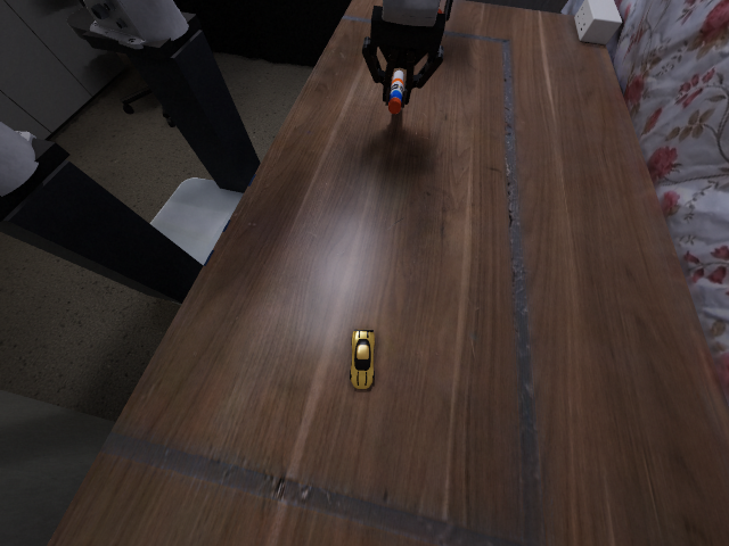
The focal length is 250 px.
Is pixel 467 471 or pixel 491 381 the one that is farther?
pixel 491 381

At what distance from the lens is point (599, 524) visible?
0.266m

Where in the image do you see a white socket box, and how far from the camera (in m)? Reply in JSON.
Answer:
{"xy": [590, 24], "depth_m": 0.651}

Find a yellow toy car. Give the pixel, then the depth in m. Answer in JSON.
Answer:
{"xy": [366, 366], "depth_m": 0.312}

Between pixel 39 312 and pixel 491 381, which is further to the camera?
pixel 39 312

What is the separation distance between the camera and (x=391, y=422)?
0.301 m

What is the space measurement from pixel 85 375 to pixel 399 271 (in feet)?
4.975

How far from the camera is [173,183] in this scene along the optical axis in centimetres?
154.1

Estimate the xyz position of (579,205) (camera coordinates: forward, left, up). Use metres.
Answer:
(0.448, -0.386, 0.122)

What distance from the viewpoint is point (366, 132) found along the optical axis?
1.685 ft

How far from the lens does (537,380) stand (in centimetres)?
32.4

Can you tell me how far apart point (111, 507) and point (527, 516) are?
443 millimetres

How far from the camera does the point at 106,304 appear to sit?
1218mm

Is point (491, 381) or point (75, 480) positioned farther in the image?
point (75, 480)

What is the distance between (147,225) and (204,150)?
389 mm

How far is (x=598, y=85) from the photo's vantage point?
60.3 cm

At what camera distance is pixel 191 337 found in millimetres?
336

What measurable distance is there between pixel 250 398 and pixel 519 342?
363 mm

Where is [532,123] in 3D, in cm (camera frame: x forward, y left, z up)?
(53.9, -36.3, 32.4)

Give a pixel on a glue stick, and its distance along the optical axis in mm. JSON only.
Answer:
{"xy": [394, 97], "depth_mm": 465}
